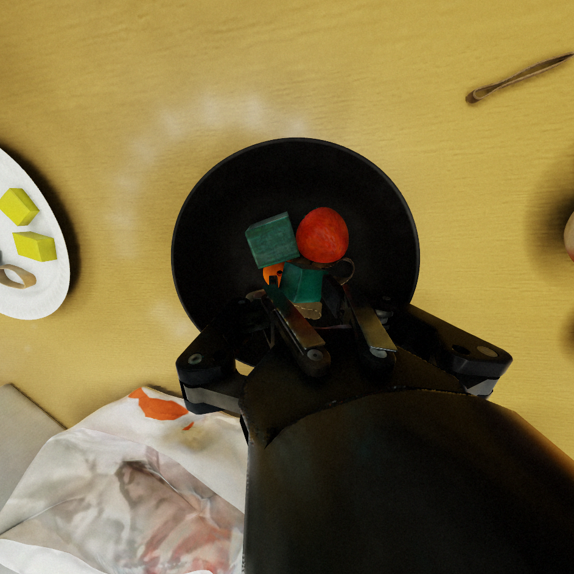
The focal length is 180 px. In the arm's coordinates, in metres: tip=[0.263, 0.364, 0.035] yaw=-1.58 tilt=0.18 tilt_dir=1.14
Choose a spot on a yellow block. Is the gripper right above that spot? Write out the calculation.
Yellow block: pixel (18, 203)
Where the gripper would land: (298, 279)
Offset right in the image ≈ -0.309 m
Offset up in the image ≈ 0.082 m
Image right, in the arm's axes = (cos(yaw), sin(yaw)) = (cos(-1.58), sin(-1.58)) = (-0.009, -1.000)
Image up, in the arm's axes = (-sin(yaw), cos(yaw)) = (1.000, -0.009)
Move = offset right × image right + offset up × image up = -0.309 × (-0.009, -1.000) + 0.082 × (1.000, -0.009) = (0.085, 0.308) m
Goal = tip + move = (0.263, 0.364) + (0.085, 0.308) = (0.348, 0.672) m
Length of the move = √(0.085² + 0.308²) = 0.320 m
Lined up (within 0.02 m)? 0.320 ≥ 0.02, so no
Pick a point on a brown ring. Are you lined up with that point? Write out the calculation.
Brown ring: pixel (0, 276)
Where the gripper would land: (298, 279)
Offset right in the image ≈ -0.398 m
Offset up in the image ≈ -0.009 m
Image right, in the arm's axes = (cos(yaw), sin(yaw)) = (cos(-1.58), sin(-1.58)) = (-0.009, -1.000)
Image up, in the arm's axes = (-sin(yaw), cos(yaw)) = (1.000, -0.009)
Move = offset right × image right + offset up × image up = -0.398 × (-0.009, -1.000) + (-0.009) × (1.000, -0.009) = (-0.005, 0.398) m
Goal = tip + move = (0.263, 0.364) + (-0.005, 0.398) = (0.258, 0.762) m
Length of the move = √((-0.005)² + 0.398²) = 0.398 m
Lined up (within 0.02 m)? 0.398 ≥ 0.02, so no
